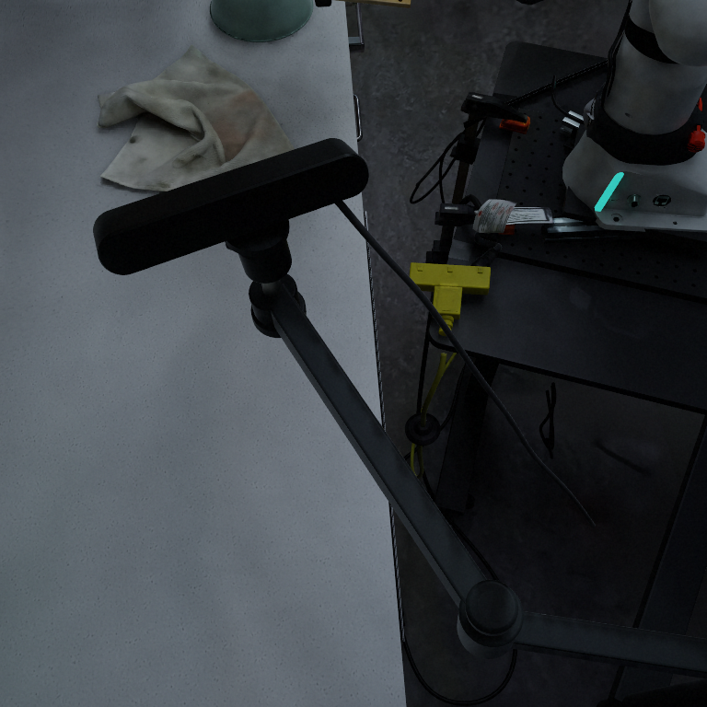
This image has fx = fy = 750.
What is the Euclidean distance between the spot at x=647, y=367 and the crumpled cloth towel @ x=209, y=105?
about 72.2 cm

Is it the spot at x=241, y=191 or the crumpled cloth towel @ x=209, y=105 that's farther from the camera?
the crumpled cloth towel @ x=209, y=105

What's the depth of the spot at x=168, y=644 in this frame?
about 75.6 cm

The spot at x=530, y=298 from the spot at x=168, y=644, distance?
about 63.1 cm

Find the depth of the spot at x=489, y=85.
about 233.6 cm

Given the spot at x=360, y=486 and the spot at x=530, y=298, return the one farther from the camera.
the spot at x=530, y=298

